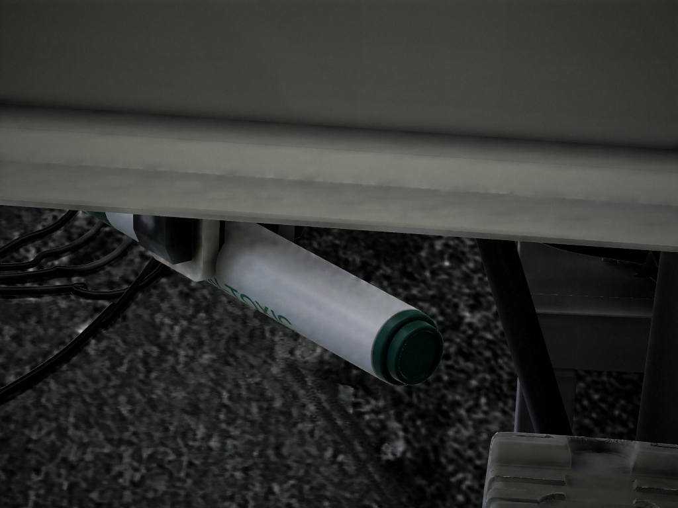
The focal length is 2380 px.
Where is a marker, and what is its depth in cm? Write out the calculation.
Location: (410, 348)
Endpoints: (307, 337), (344, 269)
Apparent size = √((344 - 307)² + (337 - 269)²) = 77 px
True size ≈ 1.7 cm
Distance from the camera = focal length · true size / apparent size = 2380 · 1.7 / 77 = 52.5 cm
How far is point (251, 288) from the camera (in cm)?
53.3
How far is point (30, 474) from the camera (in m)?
1.526
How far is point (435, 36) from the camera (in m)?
0.386
